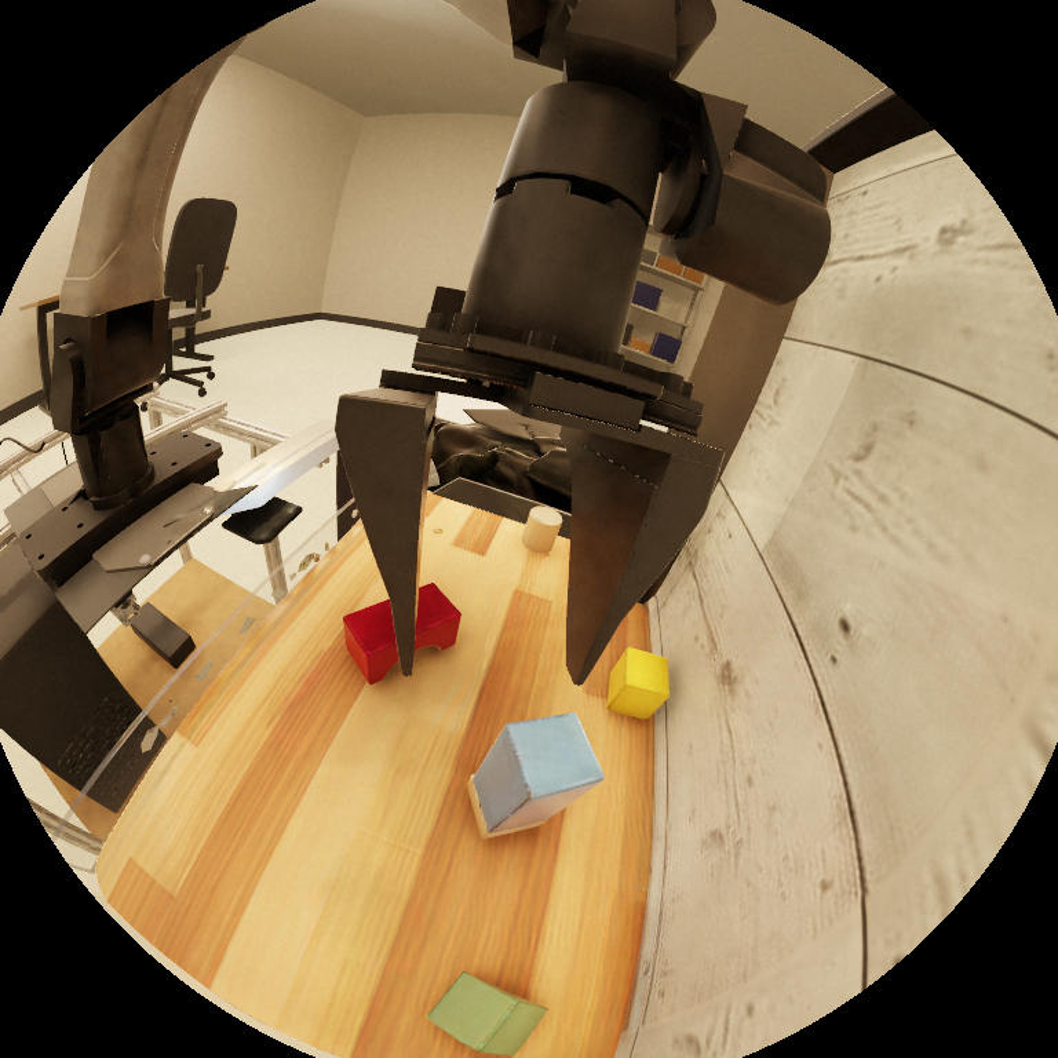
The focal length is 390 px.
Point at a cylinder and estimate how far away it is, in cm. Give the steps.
Position in the image: (536, 524)
Opposite edges: (534, 552), (548, 508)
Apparent size = sqrt((548 - 534)^2 + (552 - 508)^2) = 46 px
Actual size ≈ 3.9 cm
Depth = focal length * actual size / apparent size = 390 * 3.9 / 46 = 33.1 cm
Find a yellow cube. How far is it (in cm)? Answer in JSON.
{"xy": [638, 686], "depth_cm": 20.0}
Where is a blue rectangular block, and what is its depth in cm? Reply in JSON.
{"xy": [550, 777], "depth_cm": 10.6}
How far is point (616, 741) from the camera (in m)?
0.20
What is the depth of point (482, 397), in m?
0.13
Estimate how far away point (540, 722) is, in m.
0.12
